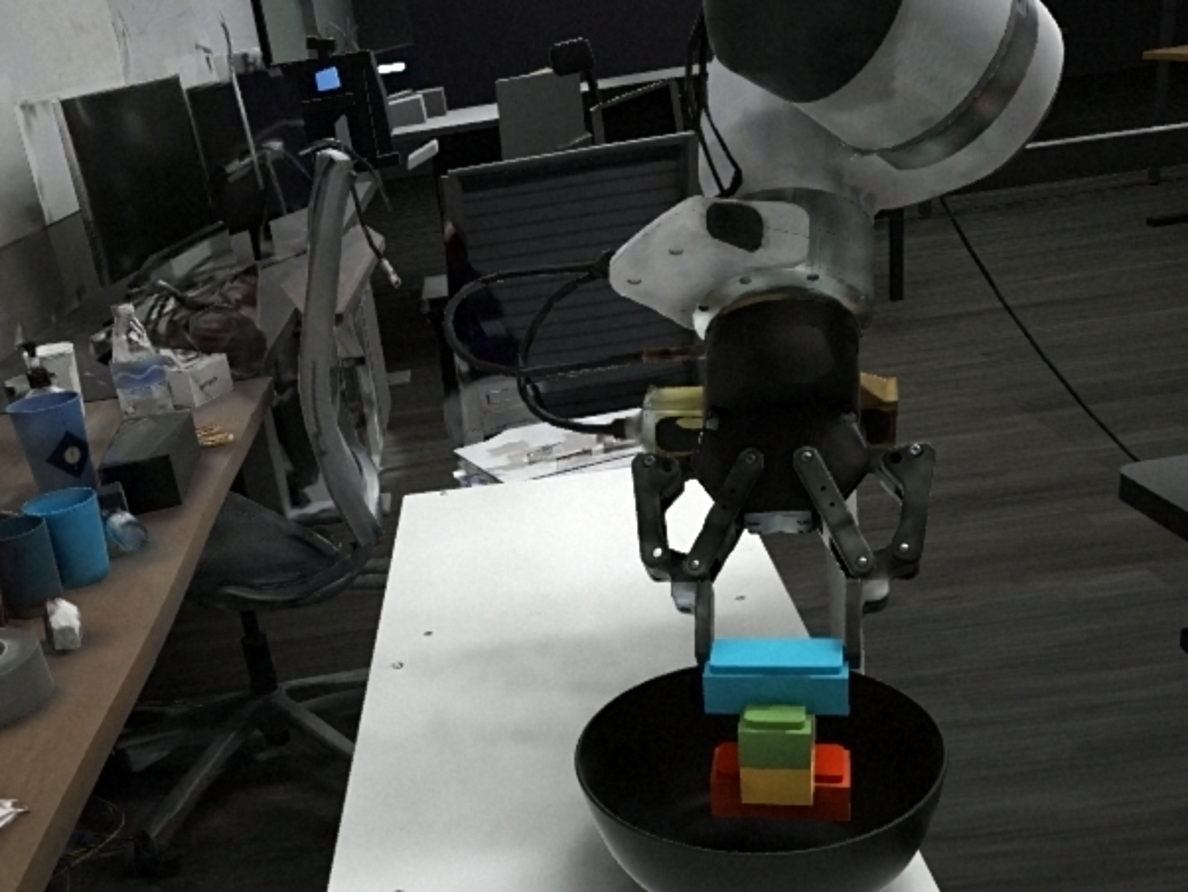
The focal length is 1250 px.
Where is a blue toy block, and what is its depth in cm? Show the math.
Pixel: (746, 675)
Edge pixels: (702, 676), (848, 676)
Span in the image = 848 - 702 = 146 px
Physical span ~ 6.3 cm
Distance = focal length * physical span / span in the image = 1250 * 6.3 / 146 = 53.9 cm
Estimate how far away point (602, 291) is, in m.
2.171
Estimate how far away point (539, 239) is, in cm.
212.9
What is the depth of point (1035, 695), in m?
2.287
